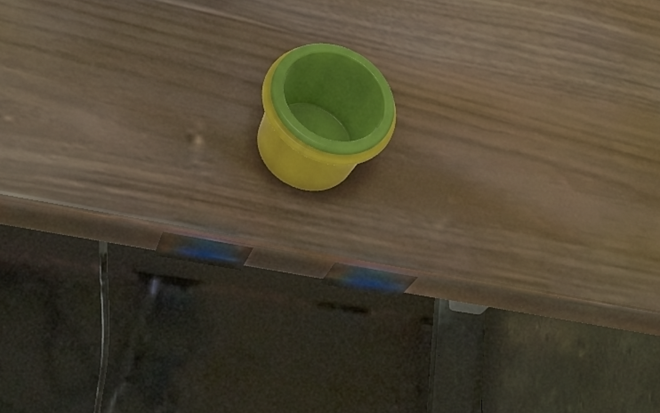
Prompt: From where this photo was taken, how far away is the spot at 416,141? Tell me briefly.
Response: Roughly 45.3 cm.

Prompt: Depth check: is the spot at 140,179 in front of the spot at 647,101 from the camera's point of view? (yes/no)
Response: Yes.

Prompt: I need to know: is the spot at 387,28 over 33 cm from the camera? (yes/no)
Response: Yes.

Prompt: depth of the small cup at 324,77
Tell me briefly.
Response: That's 42.3 cm.

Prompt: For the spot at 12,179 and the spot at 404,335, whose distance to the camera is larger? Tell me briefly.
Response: The spot at 404,335, by depth.

